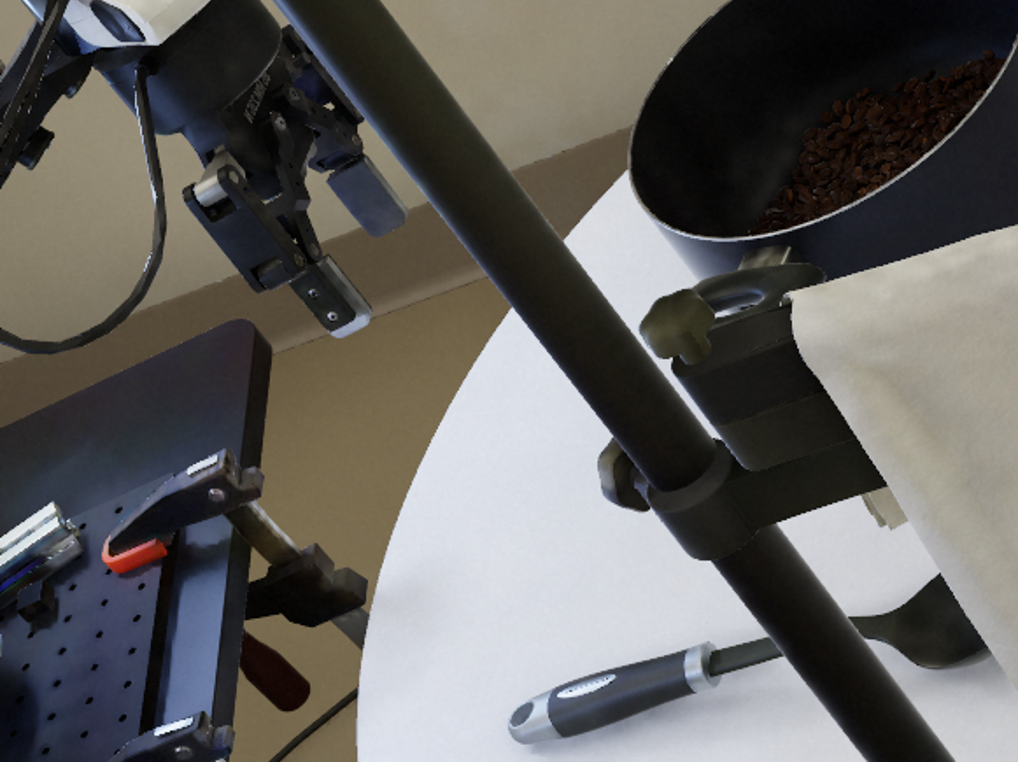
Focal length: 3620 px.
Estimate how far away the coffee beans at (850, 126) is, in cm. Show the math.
Actual span ≈ 5.0 cm
Edges: (806, 151), (882, 108)
Span in the image = √((882 − 806)² + (151 − 108)²) = 87 px
Depth = focal length × actual span ÷ span in the image = 3620 × 5.0 ÷ 87 = 208.0 cm
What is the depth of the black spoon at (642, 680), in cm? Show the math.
Actual span ≈ 2.5 cm
Edges: (636, 662), (651, 709)
Span in the image = √((651 − 636)² + (709 − 662)²) = 49 px
Depth = focal length × actual span ÷ span in the image = 3620 × 2.5 ÷ 49 = 184.7 cm
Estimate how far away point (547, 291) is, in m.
1.23
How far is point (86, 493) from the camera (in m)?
2.15
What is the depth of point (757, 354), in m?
1.23
